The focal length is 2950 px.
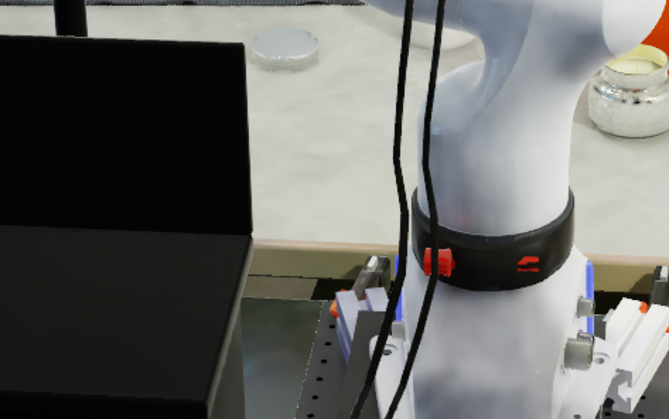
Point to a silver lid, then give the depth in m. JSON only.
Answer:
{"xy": [297, 54], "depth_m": 2.748}

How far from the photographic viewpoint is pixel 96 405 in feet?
5.952

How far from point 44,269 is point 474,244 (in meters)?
0.344

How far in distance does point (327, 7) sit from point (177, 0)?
147 millimetres

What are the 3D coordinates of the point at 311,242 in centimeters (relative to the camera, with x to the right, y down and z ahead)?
(-1.9, 2.8, 248.8)

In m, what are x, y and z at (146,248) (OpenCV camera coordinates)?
(-0.125, 0.026, 1.960)

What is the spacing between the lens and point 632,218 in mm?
2509

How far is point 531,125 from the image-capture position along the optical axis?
2080 millimetres

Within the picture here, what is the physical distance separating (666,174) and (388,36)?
1.180ft

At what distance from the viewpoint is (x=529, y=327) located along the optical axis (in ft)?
6.970

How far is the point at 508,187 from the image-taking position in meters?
2.107

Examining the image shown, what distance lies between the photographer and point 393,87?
2.718m

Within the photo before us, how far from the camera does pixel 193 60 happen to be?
190.4 cm

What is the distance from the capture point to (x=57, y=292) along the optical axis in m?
1.916

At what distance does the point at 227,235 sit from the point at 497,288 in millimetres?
247
